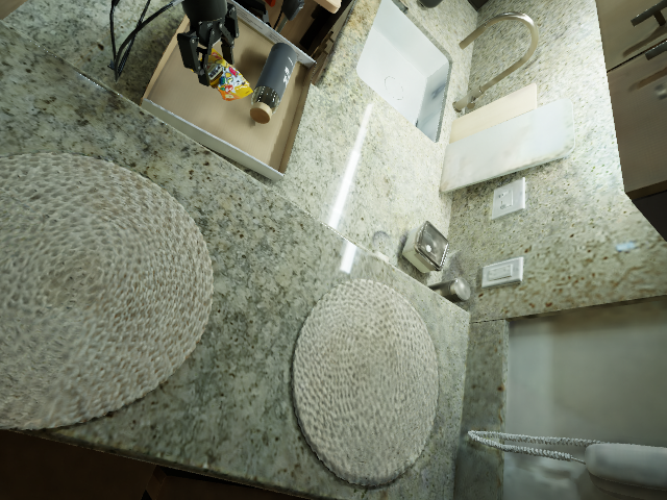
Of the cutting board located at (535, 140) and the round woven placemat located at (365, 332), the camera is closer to the round woven placemat.
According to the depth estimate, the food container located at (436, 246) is 105.8 centimetres from the camera.
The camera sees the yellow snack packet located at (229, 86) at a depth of 73.2 centimetres.
